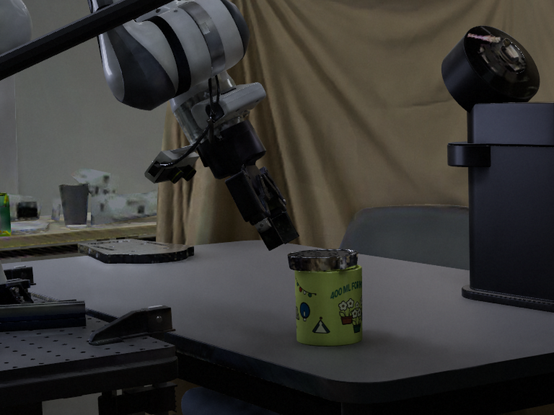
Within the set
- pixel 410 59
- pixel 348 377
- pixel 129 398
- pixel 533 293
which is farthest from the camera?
pixel 410 59

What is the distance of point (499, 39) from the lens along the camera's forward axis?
201.2cm

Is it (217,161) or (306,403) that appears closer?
(306,403)

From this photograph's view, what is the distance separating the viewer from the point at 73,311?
1.69 metres

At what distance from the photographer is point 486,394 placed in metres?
1.58

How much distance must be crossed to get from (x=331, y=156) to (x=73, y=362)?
1.47 metres

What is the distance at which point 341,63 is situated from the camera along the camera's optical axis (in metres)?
2.82

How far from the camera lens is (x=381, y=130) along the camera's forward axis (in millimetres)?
2826

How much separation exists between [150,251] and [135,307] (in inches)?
21.68

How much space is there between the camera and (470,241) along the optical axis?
2.03 metres

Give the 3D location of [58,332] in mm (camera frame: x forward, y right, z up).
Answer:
(1658, -270, -155)

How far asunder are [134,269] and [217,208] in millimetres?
449

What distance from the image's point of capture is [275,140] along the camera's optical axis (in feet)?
9.51

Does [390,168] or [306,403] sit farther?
[390,168]

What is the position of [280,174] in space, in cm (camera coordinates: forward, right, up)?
(292.2, 0.9, 7.2)

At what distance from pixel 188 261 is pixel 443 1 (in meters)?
0.72

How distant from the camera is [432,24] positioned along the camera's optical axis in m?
2.67
